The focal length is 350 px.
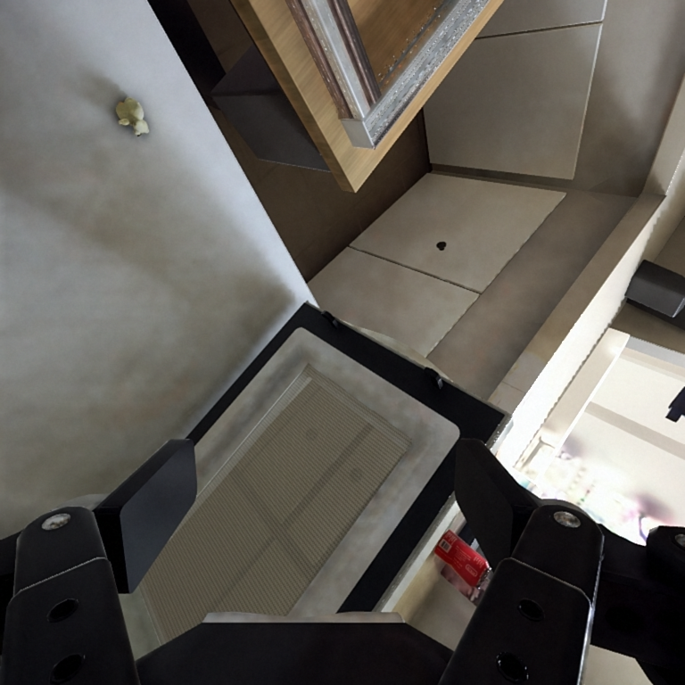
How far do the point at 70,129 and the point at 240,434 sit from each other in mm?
322

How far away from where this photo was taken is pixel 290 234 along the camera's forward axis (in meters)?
1.333

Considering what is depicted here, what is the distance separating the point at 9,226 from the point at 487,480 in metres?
0.361

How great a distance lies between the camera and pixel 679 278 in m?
1.198

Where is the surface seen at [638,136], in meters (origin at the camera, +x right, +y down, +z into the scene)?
(0.868, -0.606, 1.032)

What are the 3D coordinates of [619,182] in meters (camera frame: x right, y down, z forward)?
(0.905, -0.523, 1.149)

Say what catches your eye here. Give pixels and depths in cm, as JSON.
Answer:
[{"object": "red can", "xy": [452, 556], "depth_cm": 79.6}]

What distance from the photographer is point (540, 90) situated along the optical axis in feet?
3.641

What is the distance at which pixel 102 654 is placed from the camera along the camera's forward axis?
40 millimetres

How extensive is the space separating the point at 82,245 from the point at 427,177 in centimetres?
157.0

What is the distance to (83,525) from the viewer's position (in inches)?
2.65

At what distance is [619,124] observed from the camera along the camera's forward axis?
41.06 inches

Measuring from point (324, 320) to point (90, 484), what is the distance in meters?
0.326

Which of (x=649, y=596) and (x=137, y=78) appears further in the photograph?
(x=137, y=78)

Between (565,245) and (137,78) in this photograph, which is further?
(565,245)

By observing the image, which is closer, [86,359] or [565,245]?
[86,359]

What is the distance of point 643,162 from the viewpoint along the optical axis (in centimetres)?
106.8

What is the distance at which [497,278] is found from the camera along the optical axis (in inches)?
44.21
